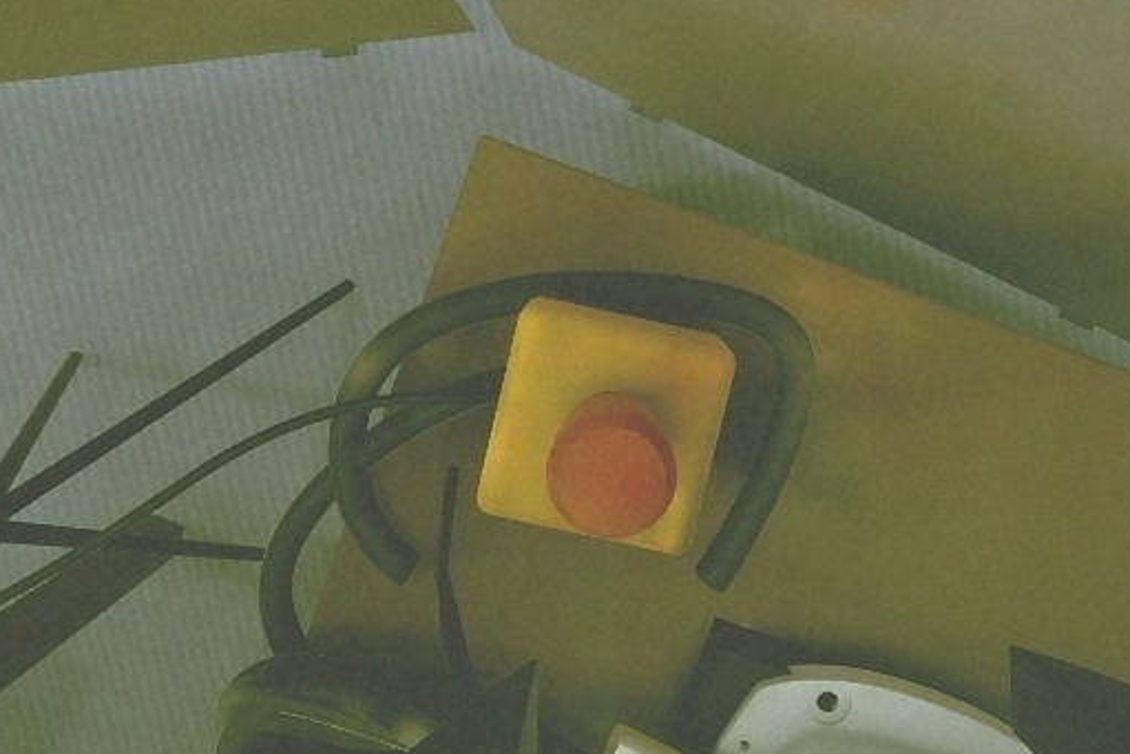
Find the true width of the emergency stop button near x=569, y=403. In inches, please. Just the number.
3
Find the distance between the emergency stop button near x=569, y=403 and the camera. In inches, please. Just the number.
10
